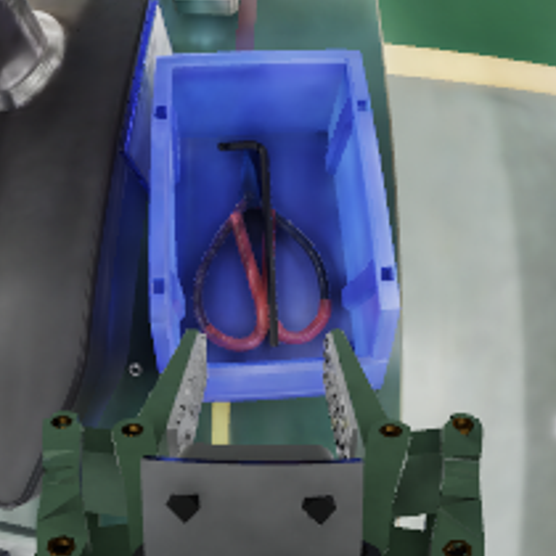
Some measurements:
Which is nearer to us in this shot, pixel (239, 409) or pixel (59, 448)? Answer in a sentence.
Looking at pixel (239, 409) and pixel (59, 448), what sits nearer the lens is pixel (59, 448).
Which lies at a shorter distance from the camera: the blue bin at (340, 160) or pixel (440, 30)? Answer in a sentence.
Between the blue bin at (340, 160) and pixel (440, 30), the one that comes first in depth is the blue bin at (340, 160).
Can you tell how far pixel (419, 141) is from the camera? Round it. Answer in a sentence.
Pixel (419, 141) is at a depth of 120 centimeters.
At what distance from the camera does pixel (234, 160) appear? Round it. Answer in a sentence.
From where the picture was taken, pixel (234, 160) is about 32 centimeters away.
